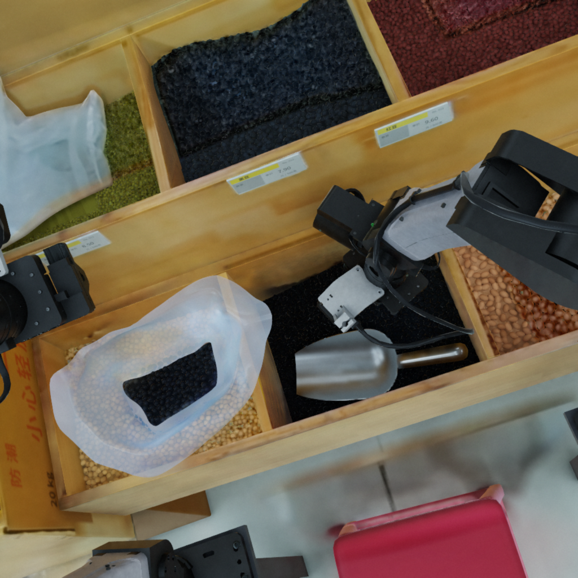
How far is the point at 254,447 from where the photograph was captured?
0.911 meters

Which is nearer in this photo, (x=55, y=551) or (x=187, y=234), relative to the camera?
(x=187, y=234)

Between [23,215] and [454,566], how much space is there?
0.794m

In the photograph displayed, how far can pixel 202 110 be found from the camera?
3.152ft

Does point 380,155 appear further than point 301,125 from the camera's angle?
No

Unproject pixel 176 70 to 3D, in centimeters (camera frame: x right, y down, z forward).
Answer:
(-15.3, -29.8, 97.1)

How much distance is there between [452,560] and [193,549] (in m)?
0.417

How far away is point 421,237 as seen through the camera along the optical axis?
687 millimetres

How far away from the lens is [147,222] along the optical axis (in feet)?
2.836

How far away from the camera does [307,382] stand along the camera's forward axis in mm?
1073

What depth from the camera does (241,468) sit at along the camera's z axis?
1.022 metres

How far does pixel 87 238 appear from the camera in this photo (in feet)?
2.806

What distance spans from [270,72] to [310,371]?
43.8 centimetres

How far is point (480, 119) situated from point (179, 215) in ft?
1.253

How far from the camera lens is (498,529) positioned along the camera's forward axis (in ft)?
3.484

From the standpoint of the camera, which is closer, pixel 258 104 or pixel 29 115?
pixel 258 104

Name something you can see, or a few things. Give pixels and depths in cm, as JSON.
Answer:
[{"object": "silver metal scoop", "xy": [351, 362], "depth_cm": 106.4}, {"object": "translucent plastic bag", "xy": [205, 344], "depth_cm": 99.4}]

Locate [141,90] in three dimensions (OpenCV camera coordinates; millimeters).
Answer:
(-186, -252, 901)
